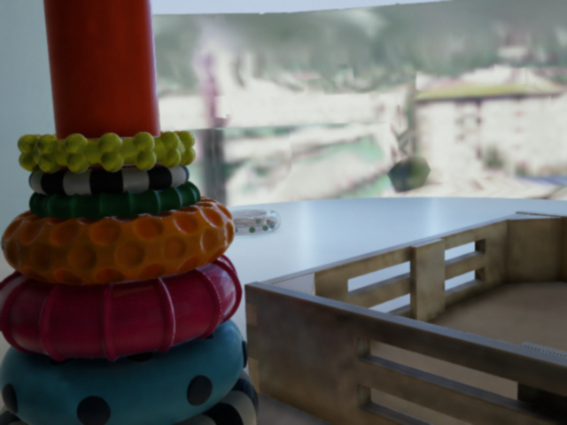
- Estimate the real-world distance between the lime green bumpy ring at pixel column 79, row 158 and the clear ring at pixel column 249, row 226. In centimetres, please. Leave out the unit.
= 50.9
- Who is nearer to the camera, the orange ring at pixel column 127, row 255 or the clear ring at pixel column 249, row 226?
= orange ring
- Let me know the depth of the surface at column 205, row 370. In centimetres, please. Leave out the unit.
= 22.7
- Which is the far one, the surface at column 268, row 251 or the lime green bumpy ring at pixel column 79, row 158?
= surface at column 268, row 251
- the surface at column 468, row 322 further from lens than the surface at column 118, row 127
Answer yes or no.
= Yes.
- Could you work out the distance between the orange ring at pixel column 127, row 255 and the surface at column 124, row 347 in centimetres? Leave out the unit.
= 3.1
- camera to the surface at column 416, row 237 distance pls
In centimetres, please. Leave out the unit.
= 67.8
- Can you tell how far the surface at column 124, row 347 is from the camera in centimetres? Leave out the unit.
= 21.3
